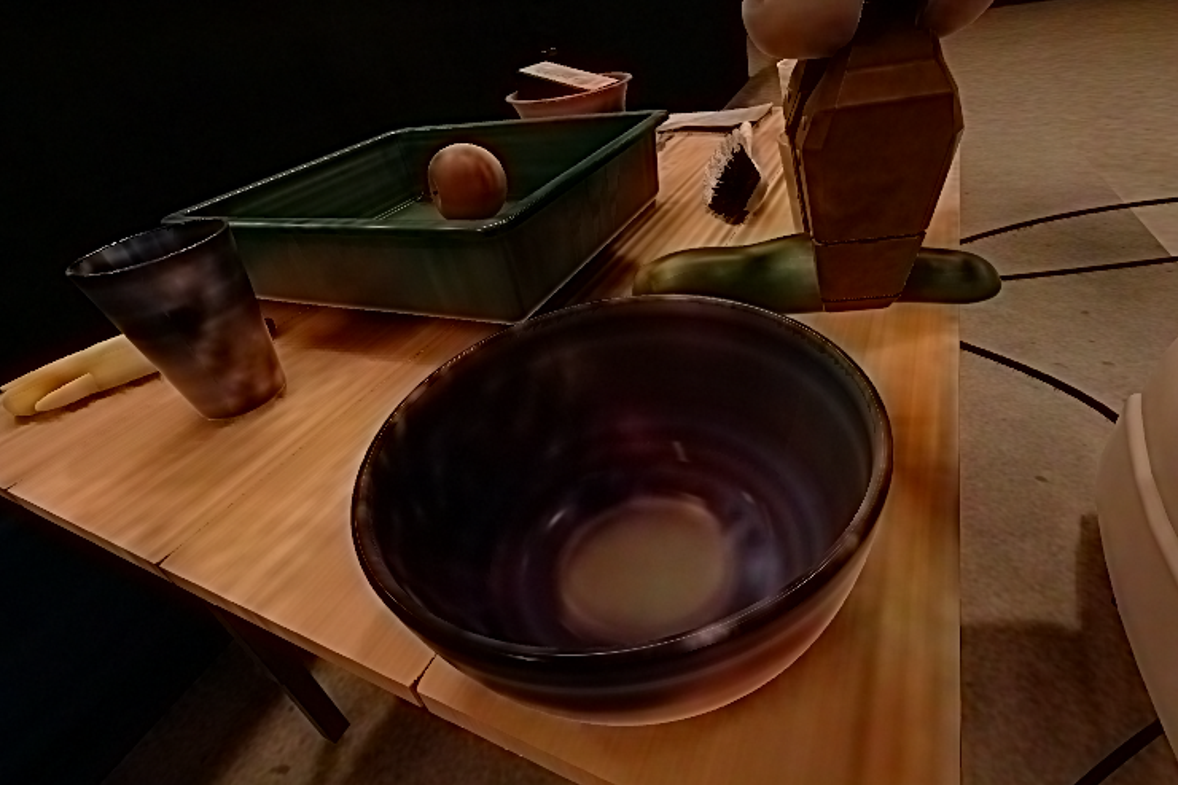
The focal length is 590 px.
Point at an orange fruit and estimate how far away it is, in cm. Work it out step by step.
Pixel: (483, 193)
Opposite edges: (428, 181), (505, 181)
Size in pixels = 505 - 428 = 77 px
Physical size: about 7.0 cm
Distance from the camera = focal length * physical size / size in pixels = 590 * 7.0 / 77 = 53.6 cm
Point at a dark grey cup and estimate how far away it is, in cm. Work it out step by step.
Pixel: (215, 309)
Opposite edges: (141, 232), (211, 420)
Size in pixels = sqrt((211 - 141)^2 + (420 - 232)^2) = 201 px
Physical size: about 11.3 cm
Distance from the camera = focal length * physical size / size in pixels = 590 * 11.3 / 201 = 33.2 cm
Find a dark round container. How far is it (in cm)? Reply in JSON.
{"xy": [648, 492], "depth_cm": 23.0}
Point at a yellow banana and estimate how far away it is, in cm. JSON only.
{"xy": [29, 394], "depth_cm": 37.1}
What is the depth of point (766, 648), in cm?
11.8
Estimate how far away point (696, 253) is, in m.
0.246
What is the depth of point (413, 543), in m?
0.172
